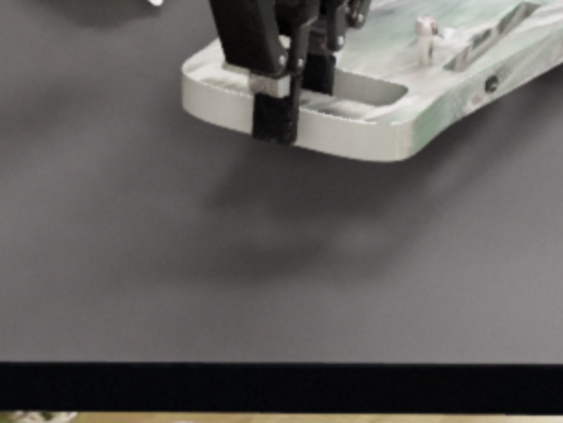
Is the spot at pixel [54, 37] or is the spot at pixel [285, 120] the farther one from the camera? Tell me briefly.
Answer: The spot at pixel [54, 37] is deeper.
Checking: how far is the spot at pixel [349, 202] from my camera right now? Round it. Tell me briefly.
Answer: 5 feet or so.
Tell me the distance between the camera and the spot at pixel [405, 133]. Round it. Tell me briefly.
Answer: Somewhere near 4 feet.
At what distance from the camera does the spot at pixel [521, 41] appear? Round it. Tell me briefly.
Answer: Roughly 5 feet from the viewpoint.
quick q: the spot at pixel [525, 63] under 8 feet from the cam?
Answer: yes
Where along the depth axis is the spot at pixel [161, 255], counting from the camera? Round it. Tell me briefly.
Answer: I'd say 4 feet.
